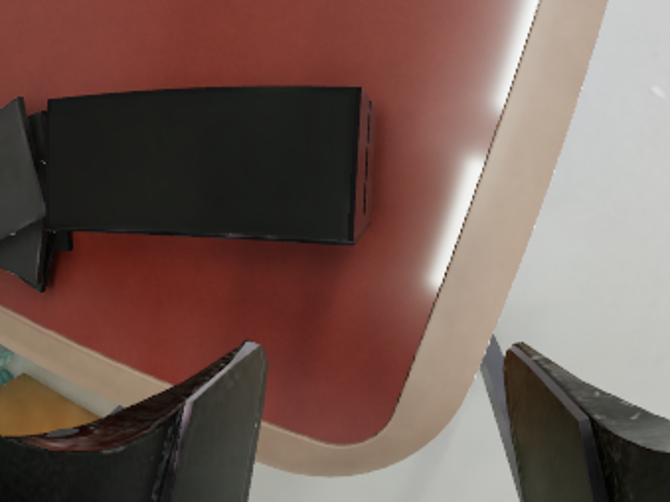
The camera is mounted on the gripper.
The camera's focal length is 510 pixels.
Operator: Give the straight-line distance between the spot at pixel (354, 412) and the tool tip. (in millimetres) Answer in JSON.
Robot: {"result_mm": 230}
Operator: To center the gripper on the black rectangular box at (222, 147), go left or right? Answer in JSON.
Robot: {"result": "left"}
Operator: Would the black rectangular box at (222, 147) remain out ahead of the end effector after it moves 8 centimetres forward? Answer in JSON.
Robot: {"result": true}
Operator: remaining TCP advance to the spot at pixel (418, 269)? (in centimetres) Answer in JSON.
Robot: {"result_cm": 14.3}
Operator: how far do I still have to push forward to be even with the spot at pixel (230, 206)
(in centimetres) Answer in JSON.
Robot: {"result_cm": 10.3}
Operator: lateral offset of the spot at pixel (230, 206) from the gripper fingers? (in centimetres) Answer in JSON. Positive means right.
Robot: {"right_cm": -7.4}
